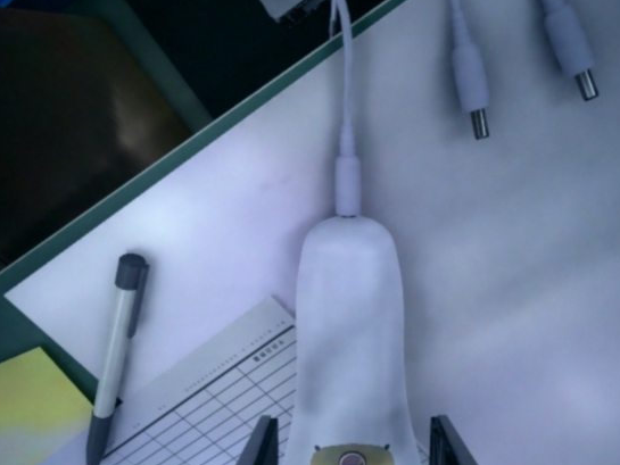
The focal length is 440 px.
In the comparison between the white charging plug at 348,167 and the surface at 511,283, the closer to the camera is the white charging plug at 348,167.
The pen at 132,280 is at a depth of two hundred eight millimetres.
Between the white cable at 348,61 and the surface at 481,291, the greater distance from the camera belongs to the surface at 481,291.
